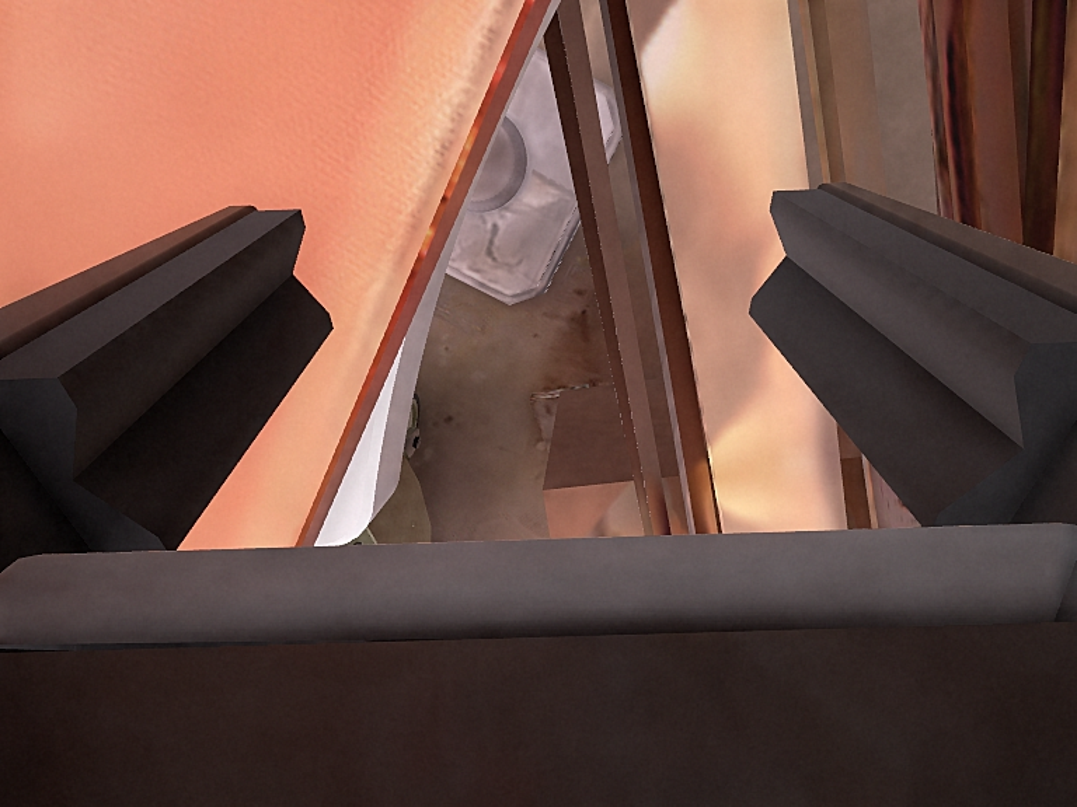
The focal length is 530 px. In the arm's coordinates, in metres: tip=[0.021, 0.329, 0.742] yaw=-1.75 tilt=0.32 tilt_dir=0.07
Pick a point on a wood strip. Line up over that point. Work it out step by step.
Wood strip: pixel (577, 48)
Where the gripper would land: (578, 249)
Gap right in the image ≈ 0.007 m
Gap up in the image ≈ 0.099 m
Image right, in the arm's axes = (cos(yaw), sin(yaw)) = (cos(-1.75), sin(-1.75)) = (-0.178, -0.984)
Image up, in the arm's axes = (-sin(yaw), cos(yaw)) = (0.984, -0.178)
Move = gap right × image right + gap up × image up = 0.007 × (-0.178, -0.984) + 0.099 × (0.984, -0.178) = (0.096, -0.025) m
Goal = tip + move = (0.021, 0.329) + (0.096, -0.025) = (0.117, 0.304) m
Distance to move = √(0.096² + (-0.025)²) = 0.099 m
Lined up to begin with (within 0.02 m)? 0.099 ≥ 0.02, so no
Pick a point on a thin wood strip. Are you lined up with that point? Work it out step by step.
Thin wood strip: pixel (561, 66)
Where the gripper would land: (578, 249)
Gap right in the image ≈ -0.002 m
Gap up in the image ≈ 0.092 m
Image right, in the arm's axes = (cos(yaw), sin(yaw)) = (cos(-1.75), sin(-1.75)) = (-0.178, -0.984)
Image up, in the arm's axes = (-sin(yaw), cos(yaw)) = (0.984, -0.178)
Move = gap right × image right + gap up × image up = -0.002 × (-0.178, -0.984) + 0.092 × (0.984, -0.178) = (0.091, -0.014) m
Goal = tip + move = (0.021, 0.329) + (0.091, -0.014) = (0.112, 0.315) m
Distance to move = √(0.091² + (-0.014)²) = 0.092 m
Lined up (within 0.02 m)? 0.092 ≥ 0.02, so no
